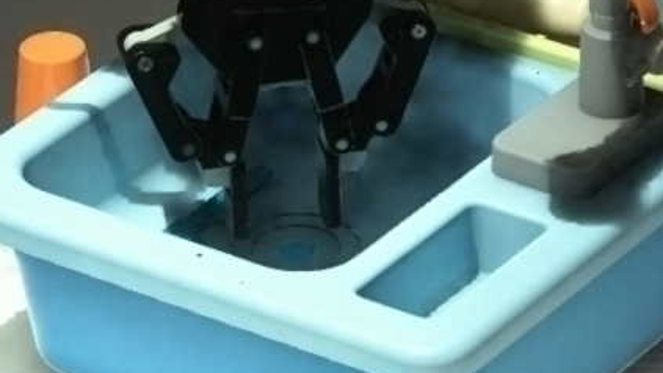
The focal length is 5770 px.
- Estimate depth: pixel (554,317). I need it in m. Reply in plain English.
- The depth of pixel (554,317) is 2.4 m.
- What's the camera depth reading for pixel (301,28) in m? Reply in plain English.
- From the viewpoint of this photo, pixel (301,28) is 2.5 m away.
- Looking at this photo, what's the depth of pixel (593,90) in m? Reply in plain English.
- The distance between the lens and pixel (593,90) is 2.5 m.
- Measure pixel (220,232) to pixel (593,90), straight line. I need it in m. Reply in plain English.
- As the crow flies, pixel (220,232) to pixel (593,90) is 0.2 m.
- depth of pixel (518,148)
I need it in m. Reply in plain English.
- Pixel (518,148) sits 2.4 m from the camera.
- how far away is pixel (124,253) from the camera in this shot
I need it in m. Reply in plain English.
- The z-distance from the camera to pixel (124,253) is 2.4 m.
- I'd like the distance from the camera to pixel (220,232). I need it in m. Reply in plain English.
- The distance from the camera to pixel (220,232) is 2.5 m.
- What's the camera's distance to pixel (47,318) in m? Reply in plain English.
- Pixel (47,318) sits 2.5 m from the camera.
